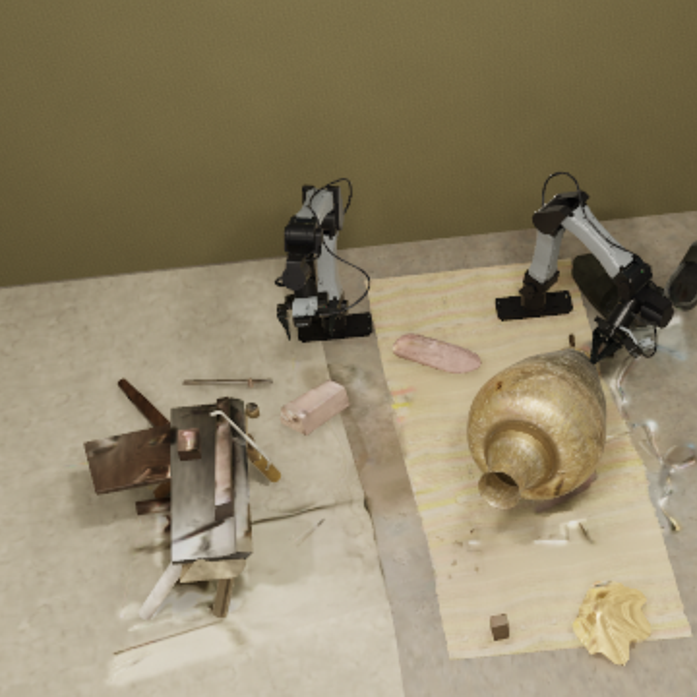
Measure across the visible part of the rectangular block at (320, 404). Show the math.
True size ≈ 17.5 cm
Edges: (285, 425), (345, 391)
Apparent size = sqrt((345 - 285)^2 + (425 - 391)^2) = 69 px
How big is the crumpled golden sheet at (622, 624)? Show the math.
True size ≈ 16.5 cm
Edges: (579, 607), (650, 636)
Apparent size = sqrt((650 - 579)^2 + (636 - 607)^2) = 77 px
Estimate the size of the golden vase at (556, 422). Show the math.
True size ≈ 32.0 cm
Edges: (468, 444), (605, 411)
Apparent size = sqrt((605 - 468)^2 + (444 - 411)^2) = 141 px
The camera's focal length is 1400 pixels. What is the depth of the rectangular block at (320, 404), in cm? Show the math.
Depth = focal length * true size / apparent size = 1400 * 17.5 / 69 = 355.1 cm
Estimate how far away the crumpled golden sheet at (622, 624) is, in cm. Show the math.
Depth = focal length * true size / apparent size = 1400 * 16.5 / 77 = 300.0 cm
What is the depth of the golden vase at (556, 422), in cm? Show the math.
Depth = focal length * true size / apparent size = 1400 * 32.0 / 141 = 317.7 cm
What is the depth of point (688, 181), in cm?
382.8
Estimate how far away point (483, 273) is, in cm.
383.8
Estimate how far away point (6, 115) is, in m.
3.526
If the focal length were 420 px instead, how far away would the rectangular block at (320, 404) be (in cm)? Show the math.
Depth = focal length * true size / apparent size = 420 * 17.5 / 69 = 106.5 cm
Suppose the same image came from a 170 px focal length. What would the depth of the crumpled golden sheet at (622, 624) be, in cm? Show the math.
Depth = focal length * true size / apparent size = 170 * 16.5 / 77 = 36.4 cm
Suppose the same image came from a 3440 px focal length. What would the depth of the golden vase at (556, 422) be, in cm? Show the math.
Depth = focal length * true size / apparent size = 3440 * 32.0 / 141 = 780.7 cm
